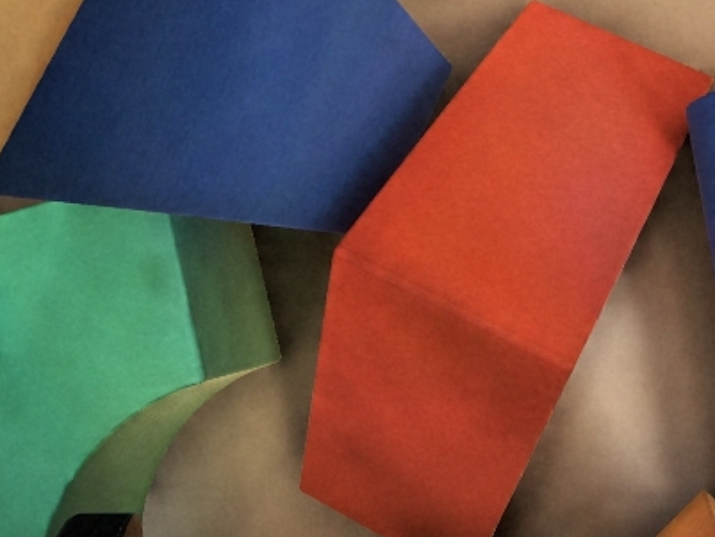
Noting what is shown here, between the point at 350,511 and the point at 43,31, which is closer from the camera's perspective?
the point at 43,31

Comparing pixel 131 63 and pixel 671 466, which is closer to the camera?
pixel 131 63

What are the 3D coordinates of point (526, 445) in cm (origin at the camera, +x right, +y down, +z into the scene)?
(2.5, 2.6, 14.8)

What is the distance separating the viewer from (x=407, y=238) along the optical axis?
14.3 centimetres

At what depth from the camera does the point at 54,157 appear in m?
0.081

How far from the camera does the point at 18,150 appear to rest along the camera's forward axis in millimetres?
77

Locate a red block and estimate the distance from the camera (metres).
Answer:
(428, 302), 0.137 metres

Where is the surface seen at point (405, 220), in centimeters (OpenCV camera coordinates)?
(0.7, -0.7, 14.5)

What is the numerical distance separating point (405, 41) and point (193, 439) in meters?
0.095

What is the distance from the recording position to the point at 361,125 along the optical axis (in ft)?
0.494

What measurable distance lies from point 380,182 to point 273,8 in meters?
0.074

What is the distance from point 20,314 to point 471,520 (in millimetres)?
83

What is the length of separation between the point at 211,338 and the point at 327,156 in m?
0.043

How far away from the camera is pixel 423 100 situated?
0.179 metres

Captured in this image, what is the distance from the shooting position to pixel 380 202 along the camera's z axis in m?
0.147

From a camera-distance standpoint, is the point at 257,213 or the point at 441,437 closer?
the point at 257,213

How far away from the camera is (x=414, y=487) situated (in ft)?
0.568

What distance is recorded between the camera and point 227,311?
0.583 feet
